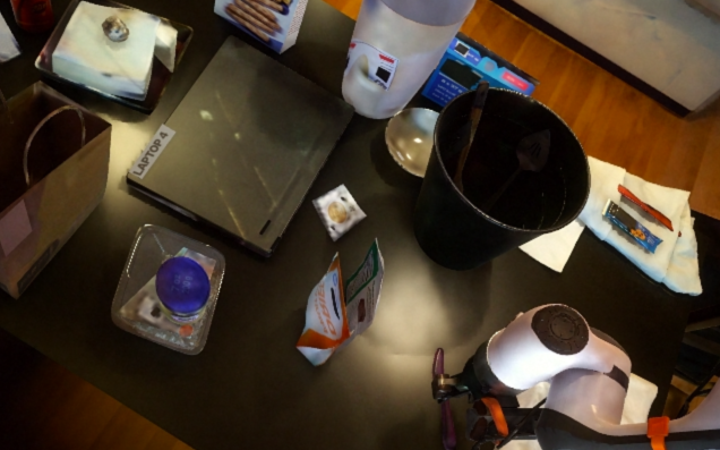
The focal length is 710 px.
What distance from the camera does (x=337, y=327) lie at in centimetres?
106.6

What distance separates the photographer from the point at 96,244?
46.84 inches

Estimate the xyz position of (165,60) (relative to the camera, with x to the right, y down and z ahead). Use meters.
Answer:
(-0.369, -0.312, 1.348)

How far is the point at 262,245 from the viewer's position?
124.3 cm

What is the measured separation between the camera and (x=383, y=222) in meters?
1.361

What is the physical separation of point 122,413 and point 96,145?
39.65 inches

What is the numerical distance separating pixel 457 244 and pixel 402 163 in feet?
0.836

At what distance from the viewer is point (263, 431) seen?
3.674 feet

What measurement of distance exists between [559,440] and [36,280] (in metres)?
0.827

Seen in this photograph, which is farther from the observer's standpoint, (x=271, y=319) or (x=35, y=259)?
(x=271, y=319)

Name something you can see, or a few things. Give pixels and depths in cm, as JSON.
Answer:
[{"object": "closed black laptop", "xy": [230, 169], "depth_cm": 129.7}, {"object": "orange white pouch", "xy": [331, 307], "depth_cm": 109.0}, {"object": "purple knife", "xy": [445, 413], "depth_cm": 120.5}, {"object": "white folded cloth", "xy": [682, 253], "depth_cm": 148.7}]

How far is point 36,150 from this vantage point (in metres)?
1.121

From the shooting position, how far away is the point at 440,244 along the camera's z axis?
1274mm

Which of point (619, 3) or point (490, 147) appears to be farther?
point (619, 3)

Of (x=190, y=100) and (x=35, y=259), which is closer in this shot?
(x=35, y=259)

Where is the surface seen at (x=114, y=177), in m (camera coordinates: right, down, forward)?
(-0.435, -0.084, 1.256)

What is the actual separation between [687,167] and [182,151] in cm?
216.9

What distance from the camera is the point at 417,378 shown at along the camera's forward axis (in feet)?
4.038
